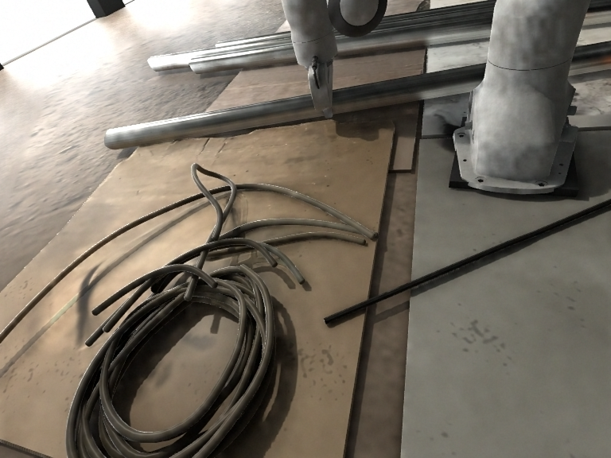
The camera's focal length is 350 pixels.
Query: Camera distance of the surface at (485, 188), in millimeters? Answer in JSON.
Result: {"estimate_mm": 541}
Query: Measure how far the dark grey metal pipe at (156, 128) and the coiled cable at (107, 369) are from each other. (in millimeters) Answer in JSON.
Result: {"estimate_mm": 636}
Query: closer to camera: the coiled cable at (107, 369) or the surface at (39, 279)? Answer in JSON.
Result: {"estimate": "coiled cable at (107, 369)"}
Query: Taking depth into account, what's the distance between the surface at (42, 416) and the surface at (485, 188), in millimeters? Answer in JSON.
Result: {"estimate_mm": 674}
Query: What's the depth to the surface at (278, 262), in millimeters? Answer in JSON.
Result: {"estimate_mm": 532}
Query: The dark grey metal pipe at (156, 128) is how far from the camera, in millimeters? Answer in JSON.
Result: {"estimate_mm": 885}
